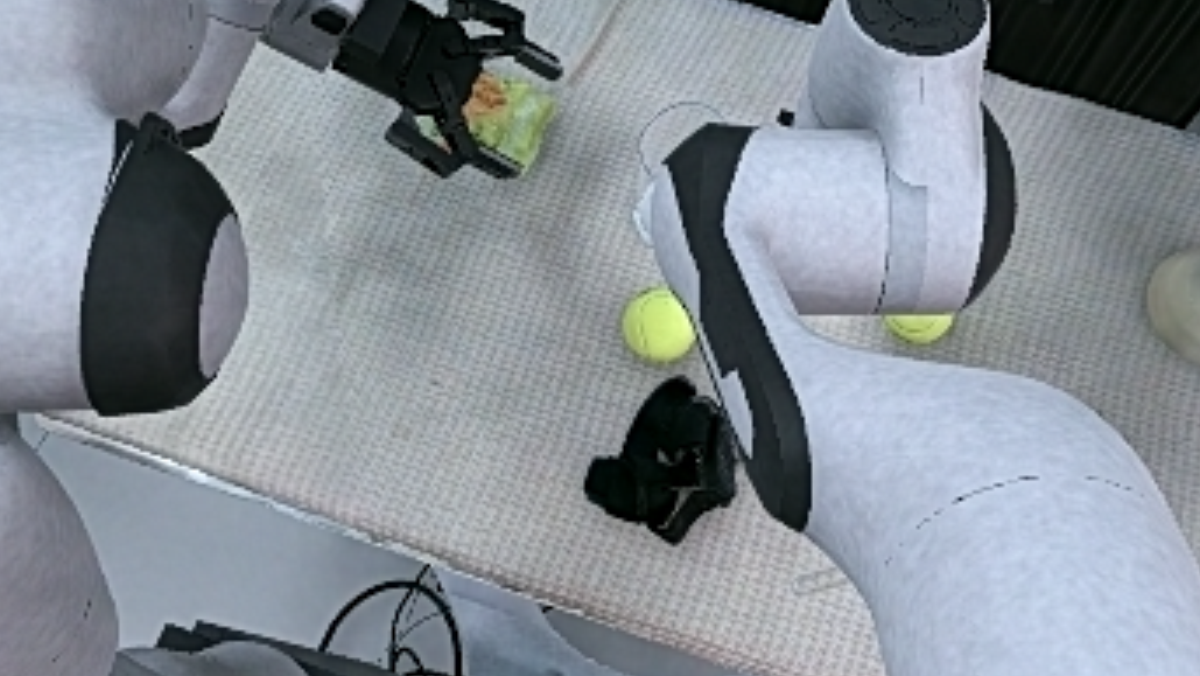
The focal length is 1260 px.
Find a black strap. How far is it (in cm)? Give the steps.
Pixel: (701, 429)
Edge pixels: (629, 431), (715, 507)
Apparent size = sqrt((715 - 629)^2 + (507 - 431)^2) = 115 px
Actual size: about 10.1 cm
Distance from the camera = focal length * actual size / apparent size = 1260 * 10.1 / 115 = 110.7 cm
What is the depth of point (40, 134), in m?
0.485
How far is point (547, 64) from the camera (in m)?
1.012
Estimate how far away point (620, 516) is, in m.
1.074
